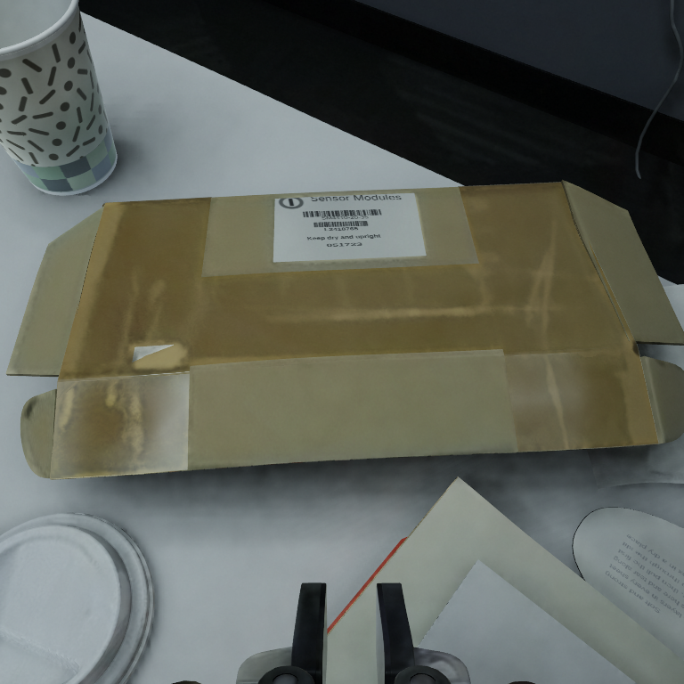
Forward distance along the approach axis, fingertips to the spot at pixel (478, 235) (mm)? 169
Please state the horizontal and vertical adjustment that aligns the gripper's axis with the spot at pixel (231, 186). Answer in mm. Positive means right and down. (-74, -132)
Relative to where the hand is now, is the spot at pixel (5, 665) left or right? left
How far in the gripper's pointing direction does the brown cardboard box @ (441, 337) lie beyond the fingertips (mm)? 121
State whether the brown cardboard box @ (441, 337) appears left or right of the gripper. right
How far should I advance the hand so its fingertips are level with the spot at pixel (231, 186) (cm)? 26.8
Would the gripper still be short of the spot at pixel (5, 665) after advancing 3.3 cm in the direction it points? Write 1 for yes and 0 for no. 1
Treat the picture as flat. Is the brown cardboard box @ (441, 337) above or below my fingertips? above
